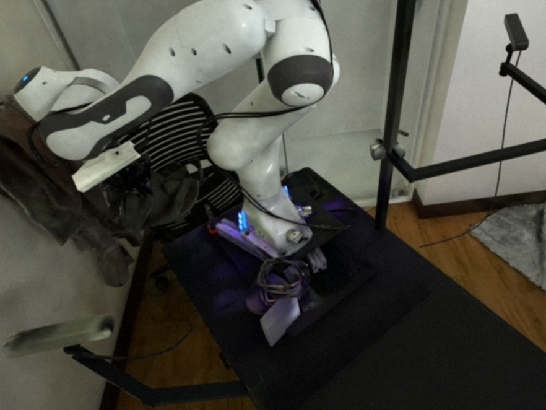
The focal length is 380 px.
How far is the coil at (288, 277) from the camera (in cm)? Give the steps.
True span ≈ 13.7 cm
Endpoints: (258, 284), (309, 273)
Apparent span = √((309 − 258)² + (284 − 273)²) = 52 px
Depth = focal length × true span ÷ apparent span = 380 × 13.7 ÷ 52 = 100.1 cm
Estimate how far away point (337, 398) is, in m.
0.763
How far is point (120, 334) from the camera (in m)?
1.671
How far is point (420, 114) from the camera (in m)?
1.970
